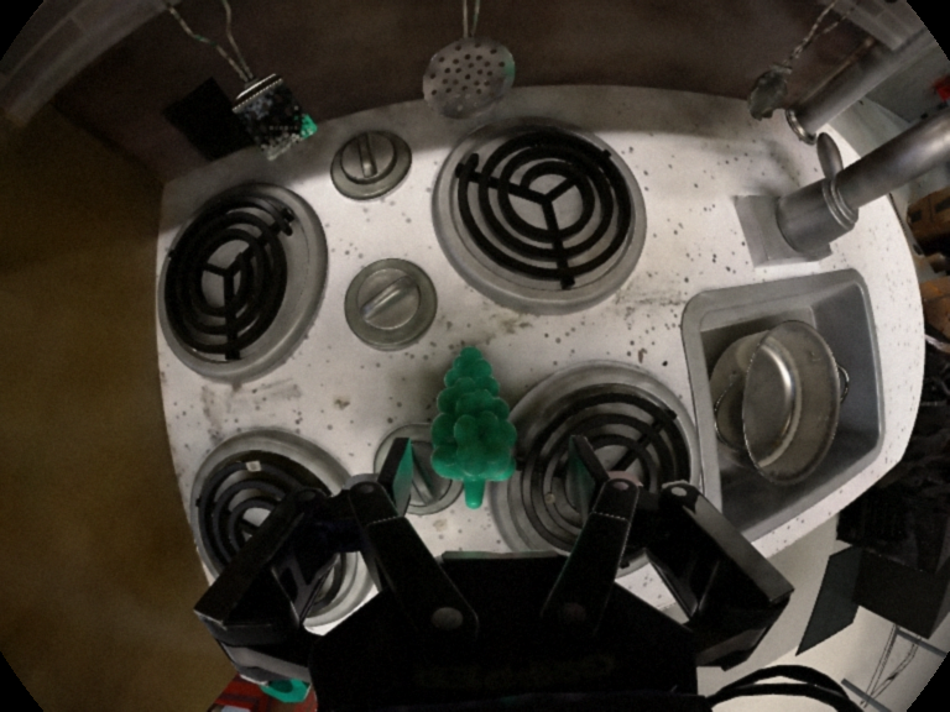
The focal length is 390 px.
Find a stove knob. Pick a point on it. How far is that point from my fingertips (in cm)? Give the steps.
Where the fingertips would meet: at (489, 452), depth ≈ 16.5 cm
Stove knob: at (385, 298), depth ≈ 19.5 cm
Ahead = object depth − fingertip depth = 19.5 − 16.5 = 3.0 cm
Right of the fingertips ≈ -5.3 cm
Down from the fingertips ≈ -7.2 cm
Distance = √(ahead² + right² + down²) = √(3.0² + (-5.3)² + (-7.2)²) = 9.4 cm
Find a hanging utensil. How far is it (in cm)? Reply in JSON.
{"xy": [766, 87], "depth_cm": 15.3}
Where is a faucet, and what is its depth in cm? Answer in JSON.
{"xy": [856, 182], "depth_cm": 9.4}
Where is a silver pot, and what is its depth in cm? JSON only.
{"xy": [770, 368], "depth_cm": 28.7}
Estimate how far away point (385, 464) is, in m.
0.131
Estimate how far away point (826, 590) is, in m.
0.755
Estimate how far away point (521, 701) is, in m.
0.031
